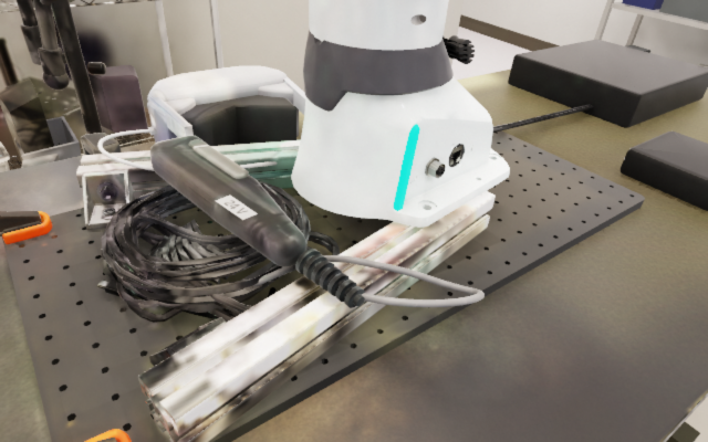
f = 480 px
the grey cable near [412, 303] z distance from camera ... 31.4 cm
the dark grey handheld controller near [191, 161] distance to camera ... 41.8 cm
point [459, 227] distance from lens ... 42.9 cm
